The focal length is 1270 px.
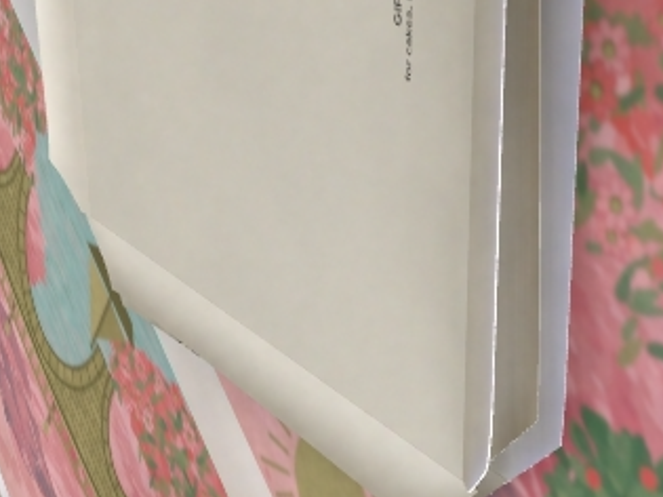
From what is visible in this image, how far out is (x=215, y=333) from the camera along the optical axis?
323 mm

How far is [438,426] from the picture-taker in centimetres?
24.0

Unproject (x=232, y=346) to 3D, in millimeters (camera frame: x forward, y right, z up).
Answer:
(316, -24, -24)

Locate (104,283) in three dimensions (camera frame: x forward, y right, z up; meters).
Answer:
(0.404, -0.071, -0.011)

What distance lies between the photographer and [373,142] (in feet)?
0.787

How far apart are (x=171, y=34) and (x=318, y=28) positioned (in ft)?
0.225

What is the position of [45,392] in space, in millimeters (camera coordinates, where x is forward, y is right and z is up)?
(481, -106, -53)

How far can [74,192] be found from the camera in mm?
383

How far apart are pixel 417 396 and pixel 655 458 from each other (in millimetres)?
56

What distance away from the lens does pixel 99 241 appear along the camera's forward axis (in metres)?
0.378

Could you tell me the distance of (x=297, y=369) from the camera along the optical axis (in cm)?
28.6

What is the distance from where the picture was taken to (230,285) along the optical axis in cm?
30.7

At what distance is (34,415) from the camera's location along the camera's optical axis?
498 millimetres

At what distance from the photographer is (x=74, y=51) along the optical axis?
36.3cm
